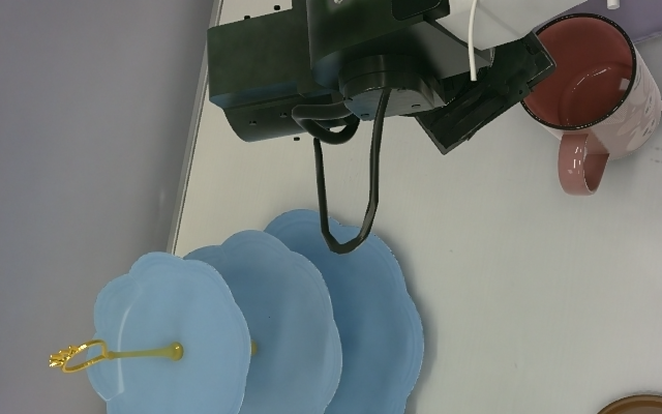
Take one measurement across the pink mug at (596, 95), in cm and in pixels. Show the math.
Actual size ~ 9.2 cm
Opposite edges: (540, 123), (648, 70)
Apparent size = sqrt((648 - 540)**2 + (123 - 70)**2) = 120 px
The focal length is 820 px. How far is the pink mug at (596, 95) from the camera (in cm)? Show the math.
Distance from the camera = focal length * actual size / apparent size = 820 * 9.2 / 120 = 62.9 cm
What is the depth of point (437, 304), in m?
0.749
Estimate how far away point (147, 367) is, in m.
0.650
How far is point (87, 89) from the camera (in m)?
0.821
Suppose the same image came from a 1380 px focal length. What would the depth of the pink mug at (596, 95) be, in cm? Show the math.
Distance from the camera = focal length * actual size / apparent size = 1380 * 9.2 / 120 = 105.8 cm
